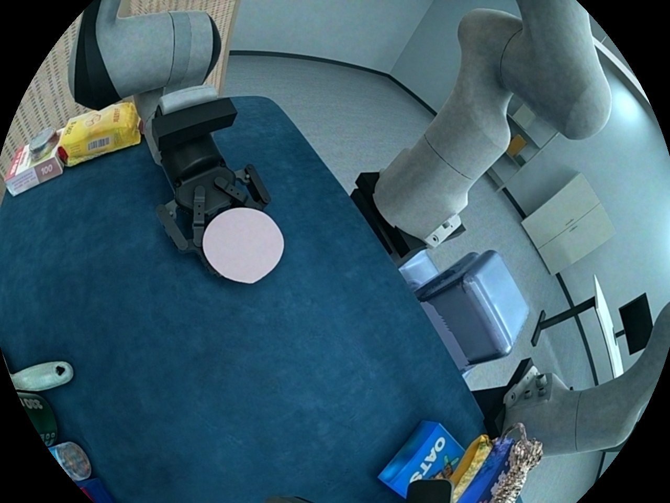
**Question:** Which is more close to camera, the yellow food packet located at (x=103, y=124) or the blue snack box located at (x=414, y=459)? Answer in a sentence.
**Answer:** Comparing how far the yellow food packet located at (x=103, y=124) and the blue snack box located at (x=414, y=459) are from the camera, the nearer is the blue snack box.

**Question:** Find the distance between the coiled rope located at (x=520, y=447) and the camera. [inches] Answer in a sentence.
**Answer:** The z-distance from the camera to the coiled rope located at (x=520, y=447) is 6.0 inches.

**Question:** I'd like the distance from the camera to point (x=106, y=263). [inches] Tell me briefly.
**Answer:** Point (x=106, y=263) appears at a camera distance of 8.1 inches.

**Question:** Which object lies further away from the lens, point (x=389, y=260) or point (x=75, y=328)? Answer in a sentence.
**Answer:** Of point (x=389, y=260) and point (x=75, y=328), the one sitting further away is point (x=389, y=260).

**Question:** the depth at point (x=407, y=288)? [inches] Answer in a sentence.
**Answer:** From where the picture was taken, point (x=407, y=288) is about 14.2 inches away.

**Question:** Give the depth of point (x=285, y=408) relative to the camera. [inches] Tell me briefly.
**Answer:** The z-distance from the camera to point (x=285, y=408) is 8.6 inches.

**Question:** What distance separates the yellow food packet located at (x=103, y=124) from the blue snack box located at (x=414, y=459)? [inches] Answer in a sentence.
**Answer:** The yellow food packet located at (x=103, y=124) and the blue snack box located at (x=414, y=459) are 26.3 inches apart.

